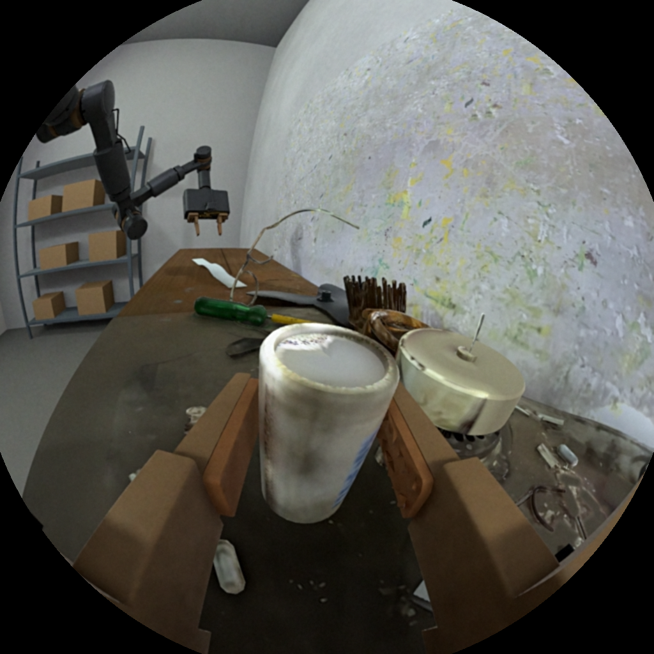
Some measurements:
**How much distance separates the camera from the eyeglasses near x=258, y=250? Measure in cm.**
approx. 32.8 cm

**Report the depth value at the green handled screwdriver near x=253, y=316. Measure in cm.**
approx. 28.8 cm

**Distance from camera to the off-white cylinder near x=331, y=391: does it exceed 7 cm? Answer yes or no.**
no

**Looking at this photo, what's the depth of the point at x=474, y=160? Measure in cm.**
approx. 23.9 cm

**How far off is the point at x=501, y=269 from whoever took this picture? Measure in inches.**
approx. 9.6 in

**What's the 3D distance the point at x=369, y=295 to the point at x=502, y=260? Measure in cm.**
approx. 18.2 cm

